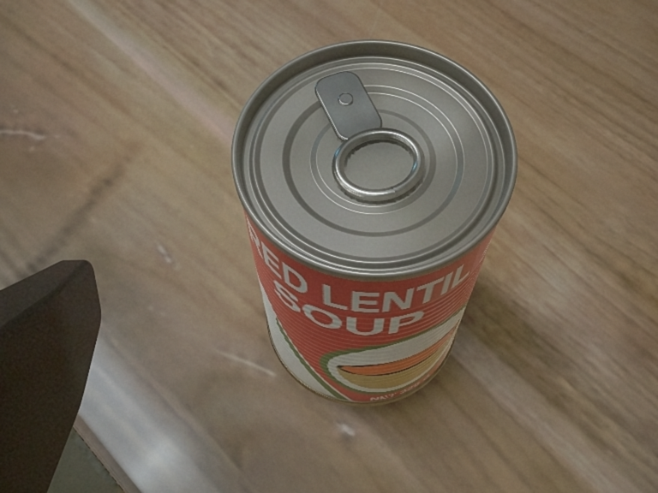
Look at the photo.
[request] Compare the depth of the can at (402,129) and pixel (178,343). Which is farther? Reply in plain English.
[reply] Probably pixel (178,343).
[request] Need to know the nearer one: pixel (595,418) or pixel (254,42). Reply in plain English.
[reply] Pixel (595,418) is in front.
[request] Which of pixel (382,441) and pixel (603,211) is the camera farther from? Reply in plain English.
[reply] Probably pixel (603,211).
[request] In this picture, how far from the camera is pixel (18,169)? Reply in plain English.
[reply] Pixel (18,169) sits about 0.297 metres away.
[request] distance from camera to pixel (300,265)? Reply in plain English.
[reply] Roughly 0.170 metres.
